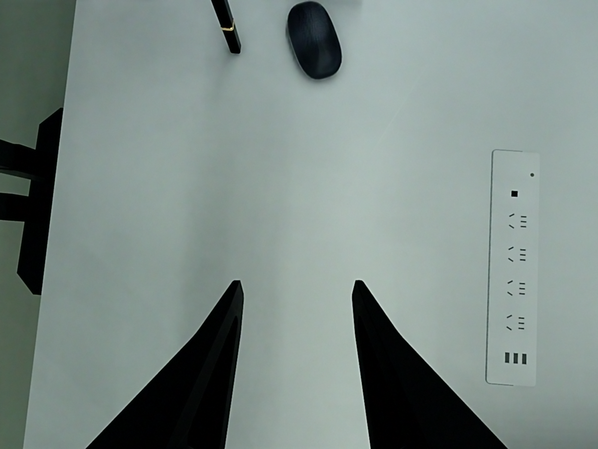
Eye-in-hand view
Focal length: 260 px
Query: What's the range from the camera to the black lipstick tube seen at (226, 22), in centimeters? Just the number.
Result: 30.2
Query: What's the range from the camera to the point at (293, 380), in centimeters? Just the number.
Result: 32.8
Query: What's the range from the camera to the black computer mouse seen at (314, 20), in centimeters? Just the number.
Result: 33.0
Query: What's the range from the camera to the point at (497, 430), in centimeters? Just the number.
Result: 32.2
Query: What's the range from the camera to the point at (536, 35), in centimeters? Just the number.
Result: 35.3
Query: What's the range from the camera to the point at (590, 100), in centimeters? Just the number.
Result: 34.6
